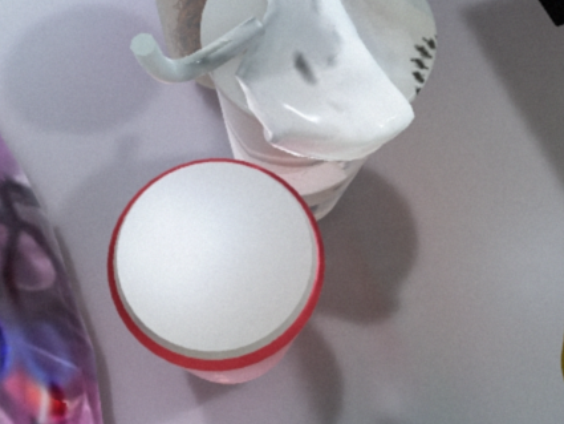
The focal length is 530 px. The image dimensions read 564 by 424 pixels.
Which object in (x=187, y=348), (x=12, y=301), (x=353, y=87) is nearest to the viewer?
(x=187, y=348)

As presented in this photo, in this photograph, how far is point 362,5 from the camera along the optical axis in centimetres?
18.7

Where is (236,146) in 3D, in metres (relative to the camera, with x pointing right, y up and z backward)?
(-0.019, 0.027, -0.223)

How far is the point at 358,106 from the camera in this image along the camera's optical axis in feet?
0.548

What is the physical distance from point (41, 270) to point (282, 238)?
0.152m

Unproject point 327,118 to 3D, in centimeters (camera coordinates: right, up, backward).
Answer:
(1.4, 2.9, -16.6)

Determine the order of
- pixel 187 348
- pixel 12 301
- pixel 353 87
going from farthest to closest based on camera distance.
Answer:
pixel 12 301 > pixel 353 87 > pixel 187 348

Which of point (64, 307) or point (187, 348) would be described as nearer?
point (187, 348)

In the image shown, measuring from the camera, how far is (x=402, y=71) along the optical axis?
0.179 m

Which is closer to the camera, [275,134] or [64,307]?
[275,134]

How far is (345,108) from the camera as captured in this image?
0.166 meters

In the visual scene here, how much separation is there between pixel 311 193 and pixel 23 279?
0.464 feet

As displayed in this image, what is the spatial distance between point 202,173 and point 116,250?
3.5 centimetres

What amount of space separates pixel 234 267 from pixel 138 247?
2.9 cm

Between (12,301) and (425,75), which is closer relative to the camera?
(425,75)

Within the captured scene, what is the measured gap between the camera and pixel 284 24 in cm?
17.9

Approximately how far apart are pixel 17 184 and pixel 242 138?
140 millimetres

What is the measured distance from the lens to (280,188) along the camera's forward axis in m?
0.167

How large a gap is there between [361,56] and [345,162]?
0.149 feet

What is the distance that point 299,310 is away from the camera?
157 millimetres

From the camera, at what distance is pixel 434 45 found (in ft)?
0.602

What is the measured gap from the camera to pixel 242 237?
16.1cm

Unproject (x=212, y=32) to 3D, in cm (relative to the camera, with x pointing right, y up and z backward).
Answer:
(-2.4, 6.1, -18.1)
